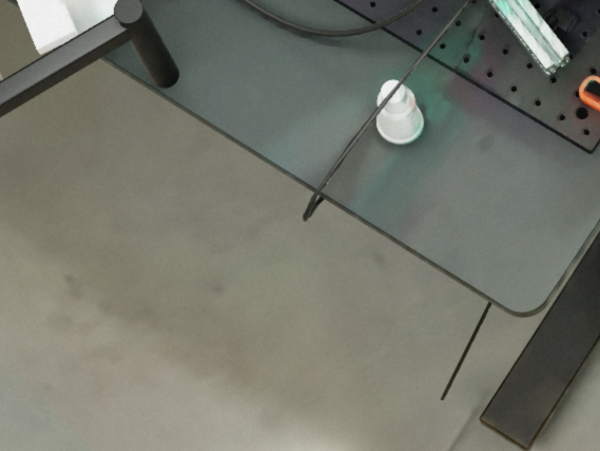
Camera distance of the white tapered cylinder @ x=408, y=118? Answer in a sentence.
Answer: Its depth is about 2.20 m.
Camera distance of the spot at pixel x=547, y=251? Answer in a sentence.
Answer: Its depth is about 2.20 m.
Camera distance of the spot at pixel x=564, y=420? Answer in a sentence.
Answer: Its depth is about 3.02 m.
Camera distance of the spot at pixel x=547, y=223? Answer in a sentence.
Answer: Its depth is about 2.21 m.
Camera distance of the spot at pixel x=535, y=405? Answer in a sentence.
Answer: Its depth is about 2.95 m.
Camera distance of the spot at pixel x=481, y=177? Answer in a sentence.
Answer: Its depth is about 2.23 m.
How far into the scene is the spot at pixel x=438, y=180, counting from the camera? Answer in a sentence.
Answer: That's 2.23 m.
